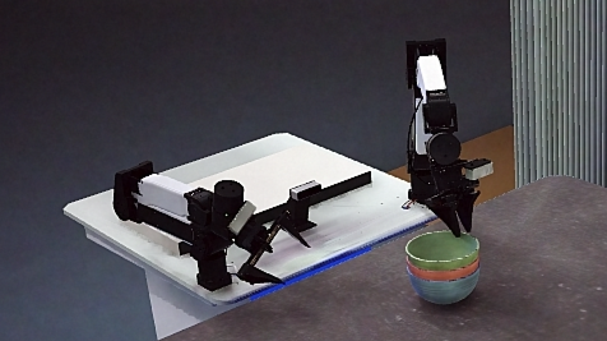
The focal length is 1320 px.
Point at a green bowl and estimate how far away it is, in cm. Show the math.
Position in the image: (444, 258)
Edges: (405, 250), (478, 250)
Apparent size = 478 - 405 = 73 px
Physical size ≈ 15.2 cm
Distance = focal length × physical size / apparent size = 1320 × 15.2 / 73 = 274.8 cm
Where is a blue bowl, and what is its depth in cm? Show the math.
Position in the image: (445, 295)
Edges: (413, 286), (476, 282)
Apparent size = √((476 - 413)² + (286 - 282)²) = 63 px
Physical size ≈ 12.8 cm
Distance = focal length × physical size / apparent size = 1320 × 12.8 / 63 = 268.2 cm
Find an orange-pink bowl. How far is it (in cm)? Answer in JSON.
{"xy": [463, 271], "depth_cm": 260.9}
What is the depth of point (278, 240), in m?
3.008
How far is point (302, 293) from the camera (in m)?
2.770
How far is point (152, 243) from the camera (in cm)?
303.3
